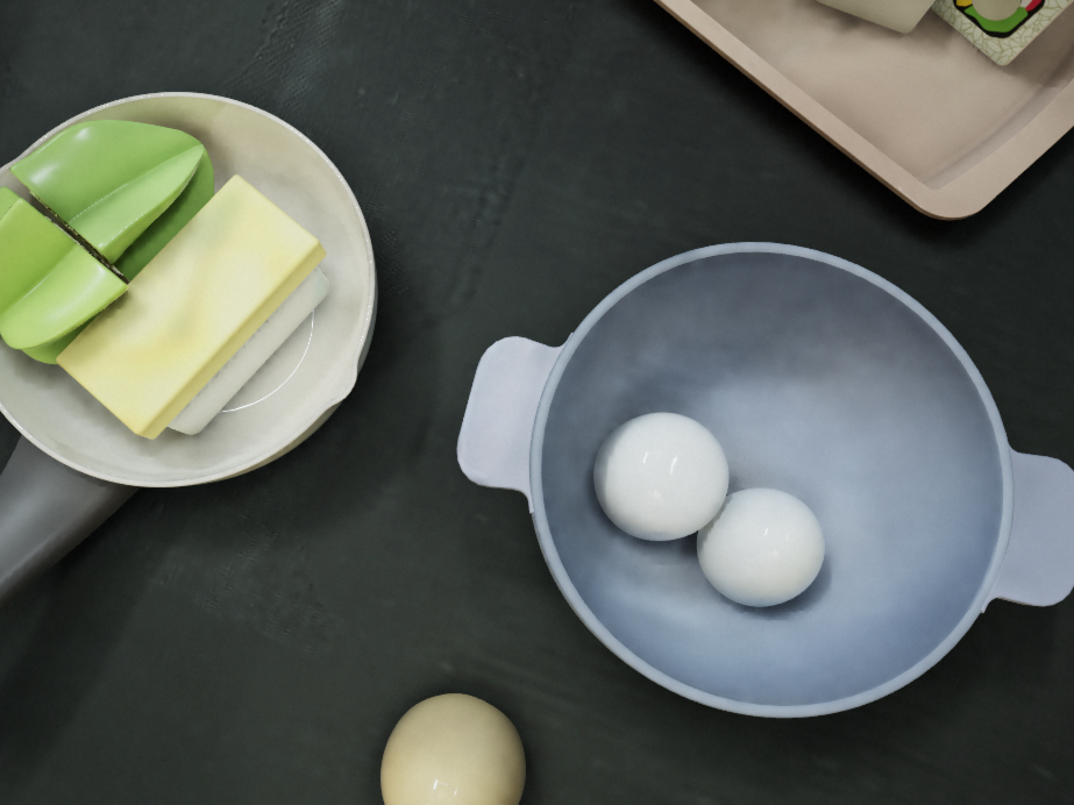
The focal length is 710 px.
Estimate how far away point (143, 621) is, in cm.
22.2
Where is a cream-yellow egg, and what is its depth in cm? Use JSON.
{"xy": [443, 800], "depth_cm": 18.3}
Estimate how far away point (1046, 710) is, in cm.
22.2
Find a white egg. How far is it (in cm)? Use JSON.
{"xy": [761, 556], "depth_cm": 19.4}
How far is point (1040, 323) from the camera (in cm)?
24.0
